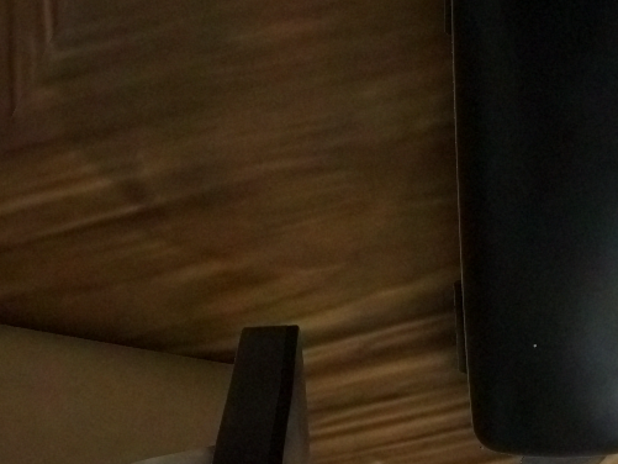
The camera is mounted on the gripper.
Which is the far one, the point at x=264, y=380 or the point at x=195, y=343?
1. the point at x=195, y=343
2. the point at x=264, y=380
1
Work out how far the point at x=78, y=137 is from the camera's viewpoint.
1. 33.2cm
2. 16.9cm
1
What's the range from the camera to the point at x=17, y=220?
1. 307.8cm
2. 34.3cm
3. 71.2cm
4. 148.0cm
2
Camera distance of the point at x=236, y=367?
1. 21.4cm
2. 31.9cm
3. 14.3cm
3
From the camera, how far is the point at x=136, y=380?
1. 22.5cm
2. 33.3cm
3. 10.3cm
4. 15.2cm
2
